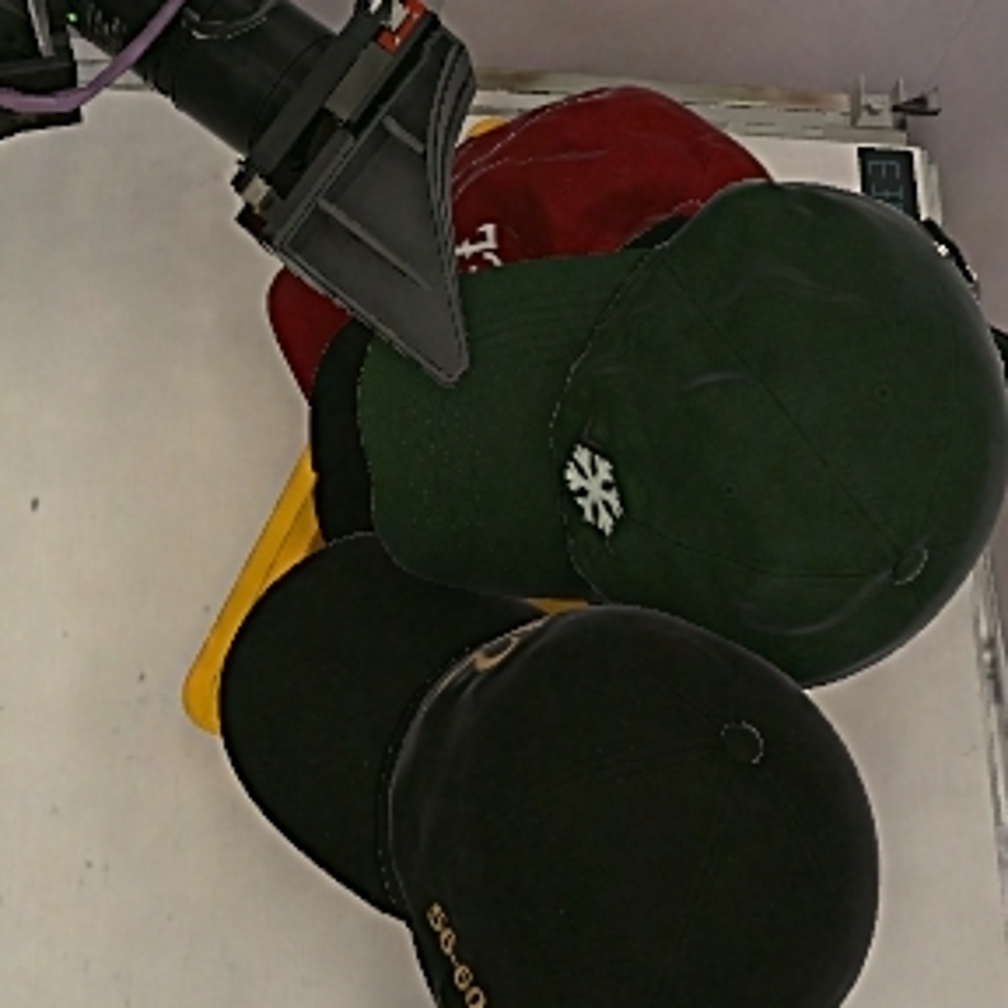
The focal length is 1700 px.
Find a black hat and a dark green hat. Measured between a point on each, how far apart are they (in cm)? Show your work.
Black hat: pixel (565, 834), depth ≈ 55.3 cm
Dark green hat: pixel (817, 474), depth ≈ 55.6 cm
Gap in the image plane ≈ 14.4 cm
Depth gap = 55.6 − 55.3 = 0.3 cm
Total distance = √(gap in the image plane² + depth gap²) = √(14.4² + 0.3²) = 14.4 cm
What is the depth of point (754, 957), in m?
0.551
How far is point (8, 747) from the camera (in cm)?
81.6
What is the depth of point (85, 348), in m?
0.890
